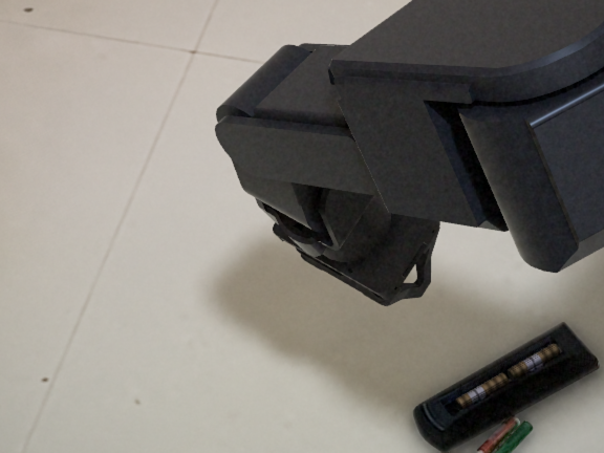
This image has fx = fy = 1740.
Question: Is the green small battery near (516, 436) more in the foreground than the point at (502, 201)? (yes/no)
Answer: No.

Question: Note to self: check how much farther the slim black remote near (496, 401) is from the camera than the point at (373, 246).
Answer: 307 mm.

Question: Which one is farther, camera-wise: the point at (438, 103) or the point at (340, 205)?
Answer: The point at (340, 205).

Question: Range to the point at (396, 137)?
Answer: 880 mm.

